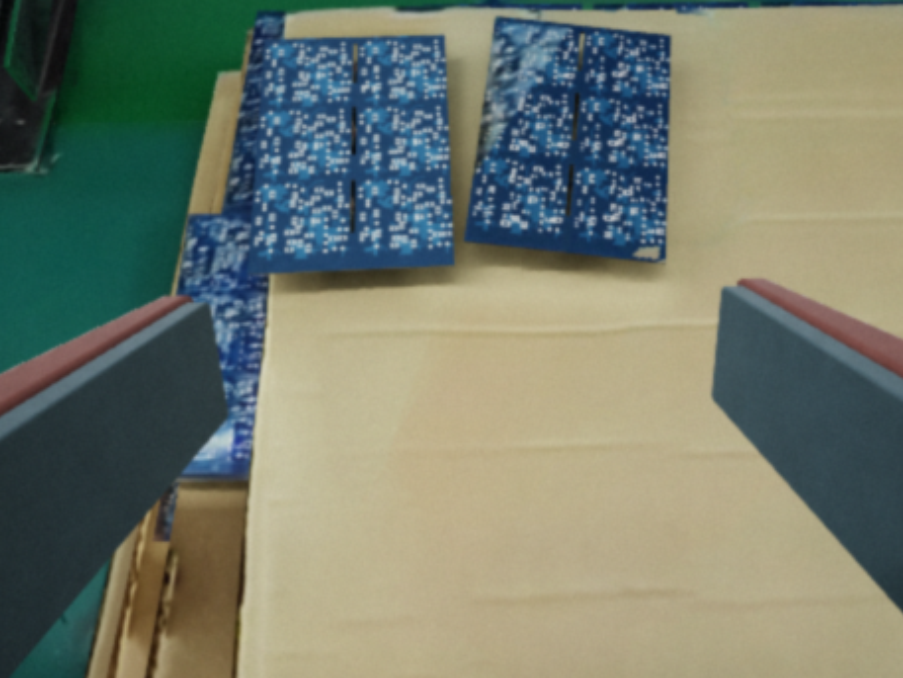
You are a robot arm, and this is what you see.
- need to line up on the circuit board panel at <396, 157>, how much each way
- left 3.7 cm, then up 2.0 cm
- Would the hand remain short of the circuit board panel at <396, 157> following a 10 cm forward move along its axis? (yes/no)
- yes
- Which of the spot at <465, 64> and the spot at <259, 507> is closer to the fingertips of the robot arm?
- the spot at <259, 507>
